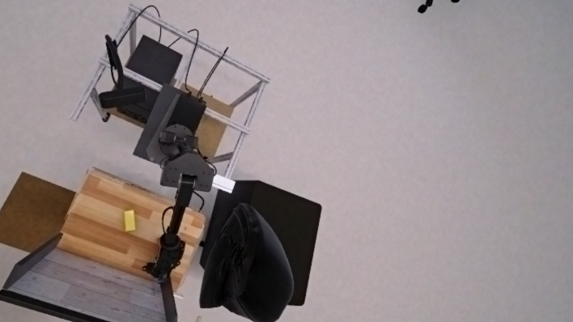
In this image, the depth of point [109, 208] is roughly 86.5 cm.
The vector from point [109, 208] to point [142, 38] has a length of 60.4 cm.
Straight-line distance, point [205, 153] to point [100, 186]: 56.9 cm.
